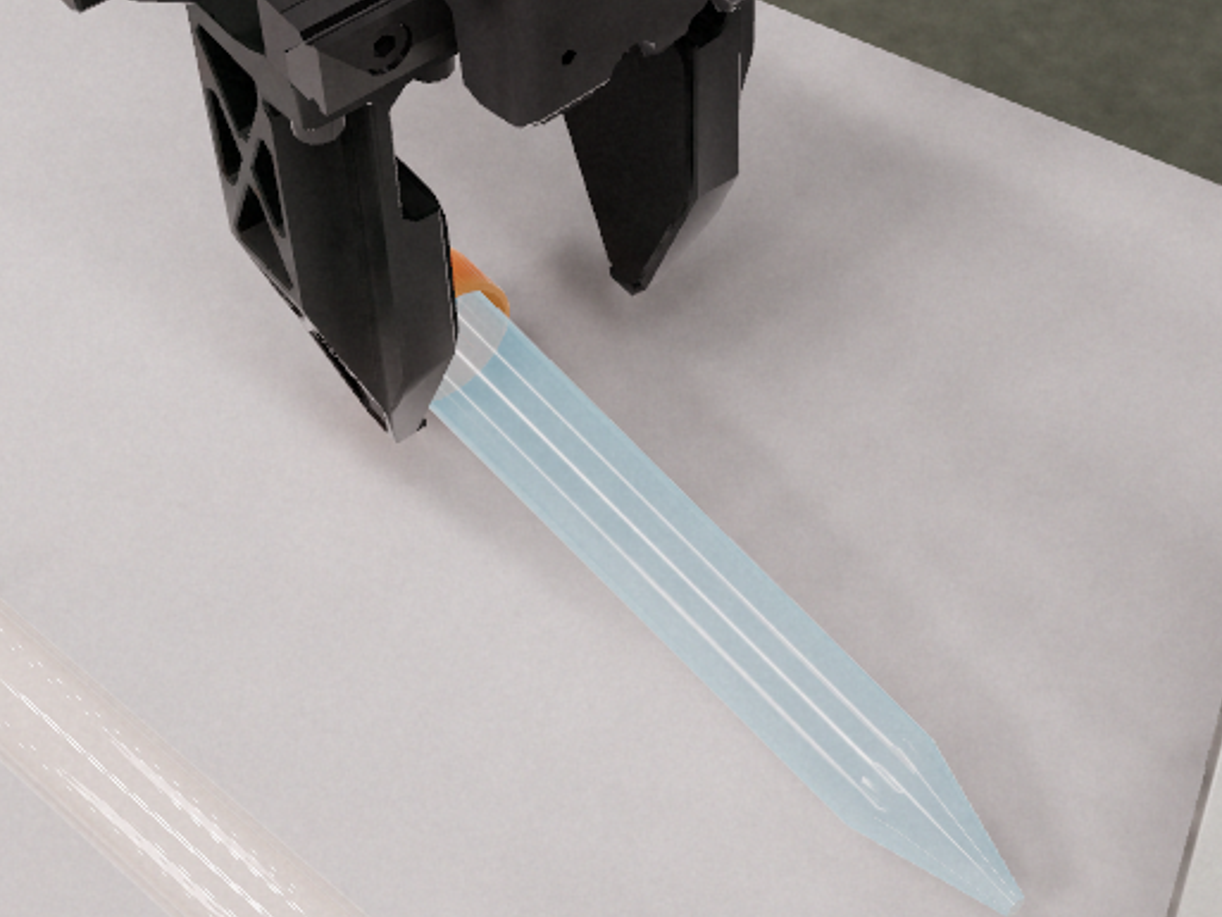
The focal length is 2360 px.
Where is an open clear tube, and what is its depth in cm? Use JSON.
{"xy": [58, 734], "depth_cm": 28.6}
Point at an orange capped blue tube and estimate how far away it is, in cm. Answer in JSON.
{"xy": [882, 775], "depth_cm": 27.8}
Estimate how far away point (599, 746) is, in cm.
29.9
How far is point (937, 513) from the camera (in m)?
0.319
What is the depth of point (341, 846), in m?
0.292
